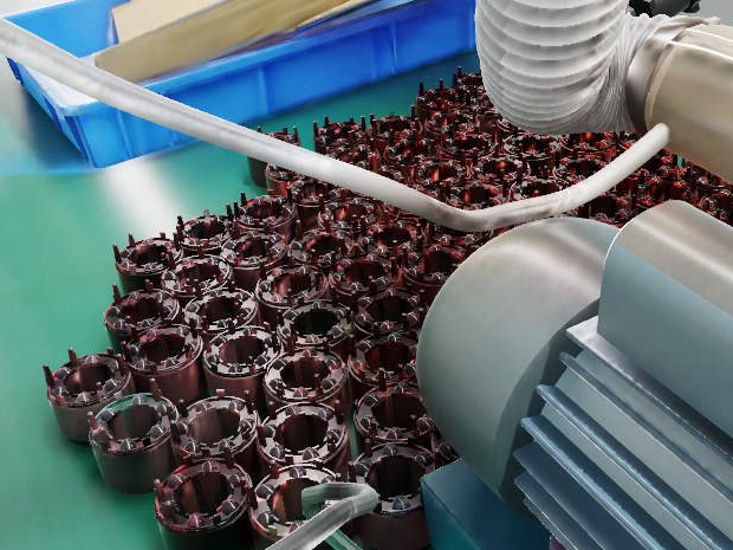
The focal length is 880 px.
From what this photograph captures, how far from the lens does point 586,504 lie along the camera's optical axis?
0.977 feet

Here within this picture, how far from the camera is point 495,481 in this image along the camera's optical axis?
1.079 feet

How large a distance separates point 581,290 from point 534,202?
0.587 ft

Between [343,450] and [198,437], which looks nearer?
[343,450]

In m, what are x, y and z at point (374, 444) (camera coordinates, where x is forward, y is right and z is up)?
(0.457, 0.004, -0.088)

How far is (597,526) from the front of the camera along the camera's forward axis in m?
0.289

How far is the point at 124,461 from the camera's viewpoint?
46.5cm

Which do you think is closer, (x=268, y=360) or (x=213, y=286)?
(x=268, y=360)

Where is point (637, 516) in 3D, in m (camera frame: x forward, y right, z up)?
(0.276, 0.085, -0.076)

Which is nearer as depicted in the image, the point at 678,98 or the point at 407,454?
the point at 407,454

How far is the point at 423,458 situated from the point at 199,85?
527 mm

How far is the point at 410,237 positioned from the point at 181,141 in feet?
1.101

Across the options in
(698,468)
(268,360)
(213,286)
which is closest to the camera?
(698,468)

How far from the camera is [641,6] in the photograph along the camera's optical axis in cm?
82.5

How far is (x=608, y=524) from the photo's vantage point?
0.290 meters

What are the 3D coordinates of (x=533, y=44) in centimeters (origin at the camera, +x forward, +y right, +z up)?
(40.1, 7.6, 10.5)

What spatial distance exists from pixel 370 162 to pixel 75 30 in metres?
0.561

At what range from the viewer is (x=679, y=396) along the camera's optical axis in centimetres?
26.3

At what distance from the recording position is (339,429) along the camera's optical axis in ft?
1.528

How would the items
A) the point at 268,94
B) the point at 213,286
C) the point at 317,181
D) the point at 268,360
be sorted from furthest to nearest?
the point at 268,94, the point at 317,181, the point at 213,286, the point at 268,360

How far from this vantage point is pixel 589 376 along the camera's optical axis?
296 millimetres

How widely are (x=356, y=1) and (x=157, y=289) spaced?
1.288 ft

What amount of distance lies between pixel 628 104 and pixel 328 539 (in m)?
0.305
